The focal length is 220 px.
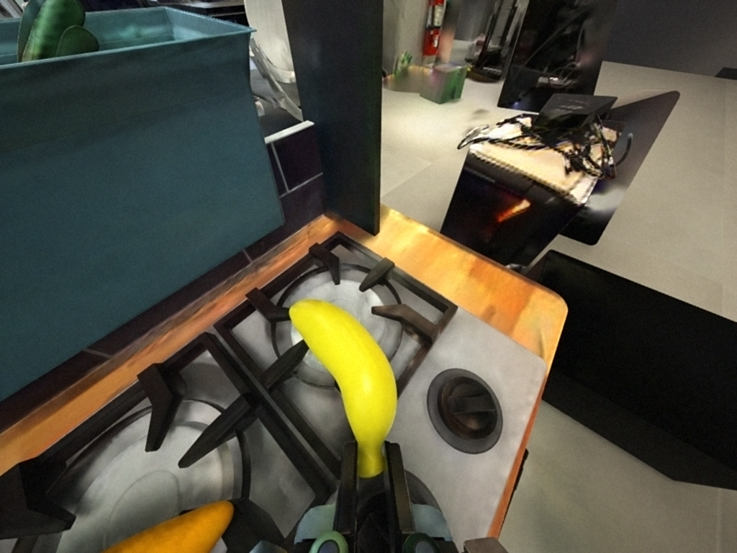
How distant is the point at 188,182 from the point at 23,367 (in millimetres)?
130

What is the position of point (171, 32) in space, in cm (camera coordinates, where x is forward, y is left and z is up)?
(14.3, 12.8, 15.9)

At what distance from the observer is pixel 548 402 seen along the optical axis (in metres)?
0.64

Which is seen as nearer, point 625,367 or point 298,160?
point 298,160

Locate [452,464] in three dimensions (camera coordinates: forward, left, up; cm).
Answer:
(12.8, -4.9, -11.0)

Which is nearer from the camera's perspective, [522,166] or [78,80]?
[78,80]

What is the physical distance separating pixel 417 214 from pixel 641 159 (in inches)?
31.22

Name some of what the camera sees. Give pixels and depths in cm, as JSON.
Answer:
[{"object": "stove knob", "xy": [461, 403], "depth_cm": 12.8}, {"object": "yellow banana", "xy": [371, 424], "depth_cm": 10.1}, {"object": "cable-covered box", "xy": [510, 158], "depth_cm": 52.8}]

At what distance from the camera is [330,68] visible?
6.33 inches

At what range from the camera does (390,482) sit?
88 mm

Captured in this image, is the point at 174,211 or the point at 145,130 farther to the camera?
the point at 174,211

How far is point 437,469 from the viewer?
0.416ft

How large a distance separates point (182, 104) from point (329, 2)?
11.2cm

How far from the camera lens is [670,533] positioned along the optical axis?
0.50 m

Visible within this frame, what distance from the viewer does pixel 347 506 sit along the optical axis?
0.259 feet

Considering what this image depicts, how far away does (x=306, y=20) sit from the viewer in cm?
15.0

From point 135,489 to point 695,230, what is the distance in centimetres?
200.1

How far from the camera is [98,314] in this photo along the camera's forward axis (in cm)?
12.9
